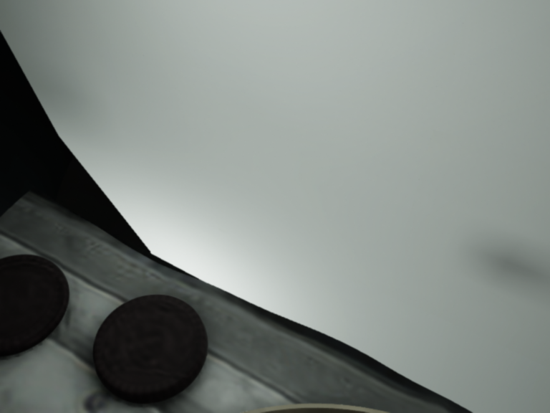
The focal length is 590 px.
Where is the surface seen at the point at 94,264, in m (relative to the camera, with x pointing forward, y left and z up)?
(0.264, 0.080, -0.026)

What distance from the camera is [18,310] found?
241 millimetres

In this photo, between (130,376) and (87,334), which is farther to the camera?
(87,334)

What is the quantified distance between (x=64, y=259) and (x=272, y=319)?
3.91 inches

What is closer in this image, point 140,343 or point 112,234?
point 140,343

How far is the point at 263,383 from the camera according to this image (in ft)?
0.739

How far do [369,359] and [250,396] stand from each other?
1.90 inches

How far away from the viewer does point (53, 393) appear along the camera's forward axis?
22.6 centimetres

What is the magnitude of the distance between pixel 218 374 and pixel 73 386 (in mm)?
56

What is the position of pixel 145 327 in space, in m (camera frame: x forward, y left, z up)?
(0.232, 0.051, -0.047)

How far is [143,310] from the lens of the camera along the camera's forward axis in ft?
0.775

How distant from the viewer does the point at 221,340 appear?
23.9cm

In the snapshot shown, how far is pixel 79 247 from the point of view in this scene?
0.885ft

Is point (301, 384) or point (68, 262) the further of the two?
point (68, 262)

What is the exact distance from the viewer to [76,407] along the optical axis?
0.223m

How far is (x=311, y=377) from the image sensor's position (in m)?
0.227

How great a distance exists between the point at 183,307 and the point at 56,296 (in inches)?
2.14
